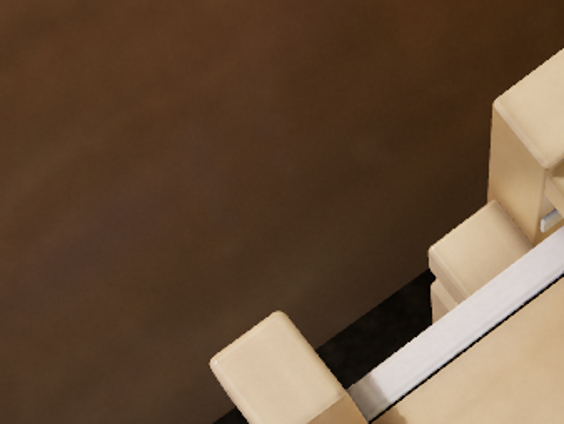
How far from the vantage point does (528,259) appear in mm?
476

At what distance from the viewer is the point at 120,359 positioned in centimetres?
87.2

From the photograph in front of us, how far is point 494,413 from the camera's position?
1.539 feet

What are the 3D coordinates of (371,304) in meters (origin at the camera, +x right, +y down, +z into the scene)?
(0.044, 0.046, 1.101)

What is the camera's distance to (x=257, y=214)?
0.814 metres

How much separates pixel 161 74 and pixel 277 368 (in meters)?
0.181

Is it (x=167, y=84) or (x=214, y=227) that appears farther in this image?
(x=214, y=227)

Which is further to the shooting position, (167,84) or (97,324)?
(97,324)

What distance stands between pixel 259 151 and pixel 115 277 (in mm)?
69

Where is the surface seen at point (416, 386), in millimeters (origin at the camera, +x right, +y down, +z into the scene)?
(29, 37, 473)

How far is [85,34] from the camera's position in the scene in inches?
21.96

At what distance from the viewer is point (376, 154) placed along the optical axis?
2.783ft

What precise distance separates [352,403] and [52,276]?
277 millimetres

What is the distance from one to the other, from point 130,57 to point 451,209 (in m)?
0.451

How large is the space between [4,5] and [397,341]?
0.684 m

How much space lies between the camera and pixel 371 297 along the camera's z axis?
3.563ft

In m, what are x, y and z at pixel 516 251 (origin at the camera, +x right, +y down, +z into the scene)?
(0.053, 0.009, 0.500)

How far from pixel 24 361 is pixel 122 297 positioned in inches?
1.63

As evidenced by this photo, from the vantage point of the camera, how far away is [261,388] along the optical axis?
1.490 feet

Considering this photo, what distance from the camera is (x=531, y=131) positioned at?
436 millimetres
